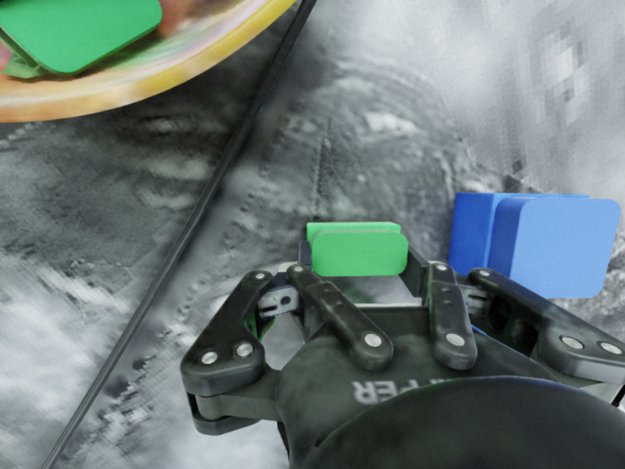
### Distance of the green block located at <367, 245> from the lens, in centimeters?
14.7 cm.

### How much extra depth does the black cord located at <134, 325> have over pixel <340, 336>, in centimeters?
10.0 cm.

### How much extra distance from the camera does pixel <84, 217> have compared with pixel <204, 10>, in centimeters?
4.9 cm.

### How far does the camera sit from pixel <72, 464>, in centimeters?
21.5 cm.

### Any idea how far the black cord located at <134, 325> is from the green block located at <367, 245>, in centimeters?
17.9 cm.

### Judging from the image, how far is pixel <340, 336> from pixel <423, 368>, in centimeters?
2.6 cm.

